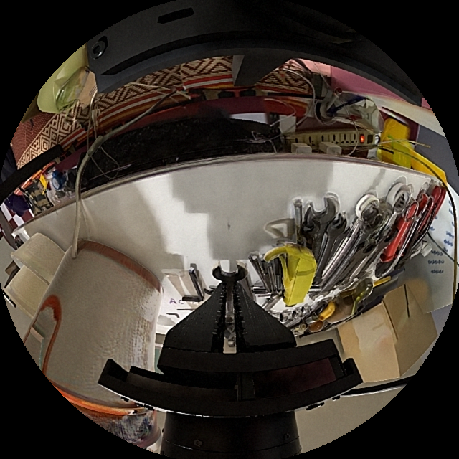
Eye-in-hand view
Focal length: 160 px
What two moves in the plane perpendicular to the gripper's axis would put the TCP in line with the power cord at x=99, y=141 in mm?
=> 127 to the left, then 132 up
On which side, left or right, of the fingers is the grey wrench at x=361, y=247?
=> right
What's the left-right separation from the fingertips to the wrench at x=336, y=259 in mm?
=> 126 to the right
How much more forward travel do the fingers need to be level with the grey wrench at x=361, y=247 in mm? Number only.
=> 13
Give the vertical distance between the gripper's pointing direction and the grey wrench at x=361, y=247 in the hand-mounted camera view. Report lengths in mm.
=> 26 up
